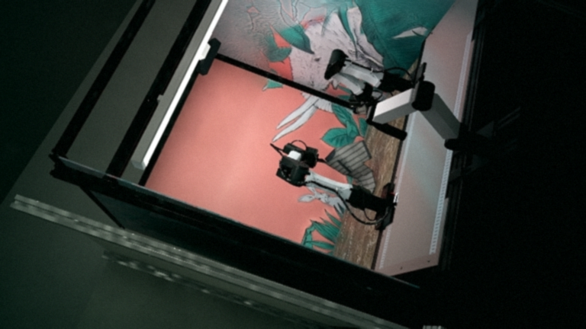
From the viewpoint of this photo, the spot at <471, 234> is 8.1ft away.
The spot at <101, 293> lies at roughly 6.9ft from the camera.
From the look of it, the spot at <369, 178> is 6.7ft from the camera.
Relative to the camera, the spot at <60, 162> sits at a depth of 4.2ft.
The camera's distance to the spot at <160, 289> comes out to 7.1ft.
